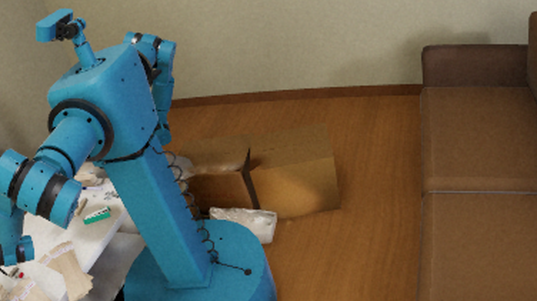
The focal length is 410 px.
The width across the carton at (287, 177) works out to 37 centimetres.
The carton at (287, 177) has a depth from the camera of 184 centimetres.
